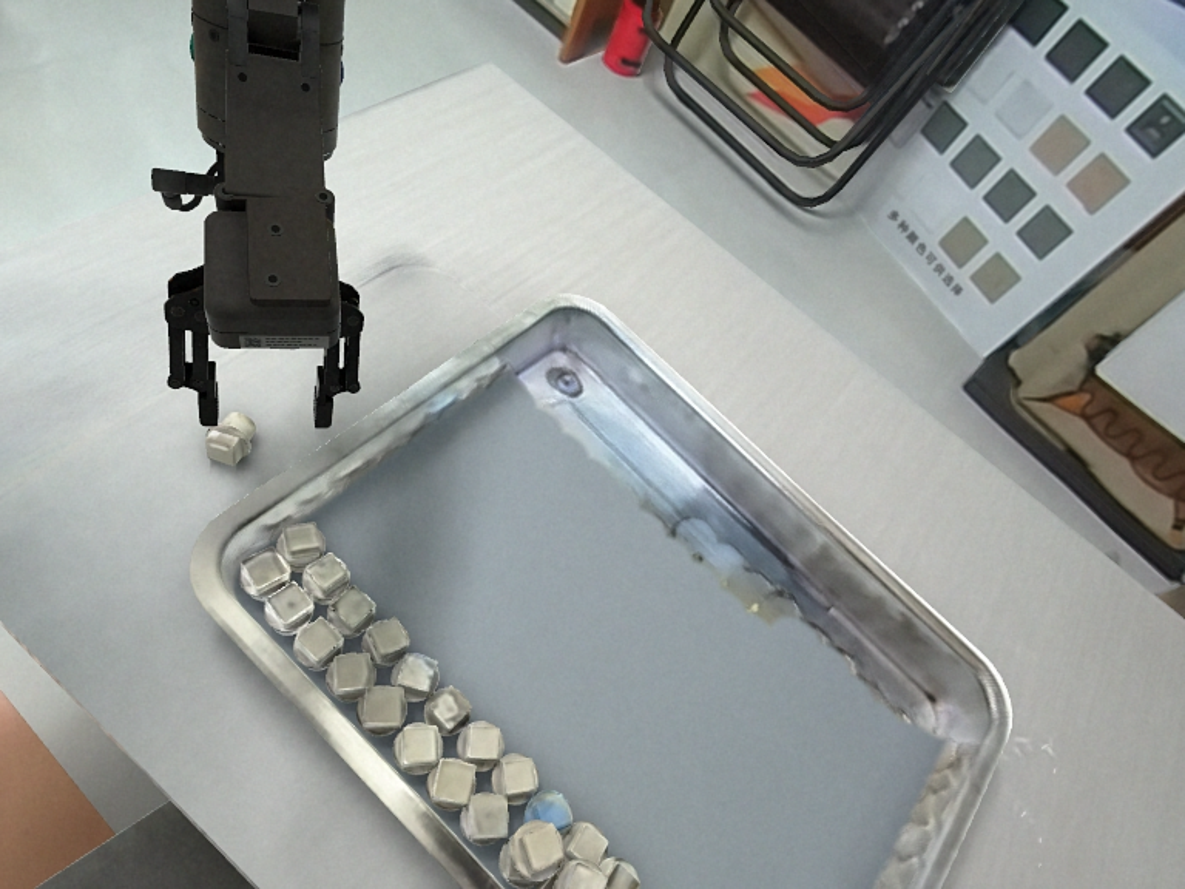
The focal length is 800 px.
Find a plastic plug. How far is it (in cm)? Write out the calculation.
Location: (235, 431)
Edges: (222, 462), (236, 412)
Size in pixels = √((236 - 222)² + (462 - 412)²) = 52 px
Actual size ≈ 3.3 cm
Distance from the camera = focal length × actual size / size in pixels = 800 × 3.3 / 52 = 50.8 cm
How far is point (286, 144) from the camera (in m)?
0.281
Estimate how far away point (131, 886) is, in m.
0.659
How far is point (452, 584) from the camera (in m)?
0.503
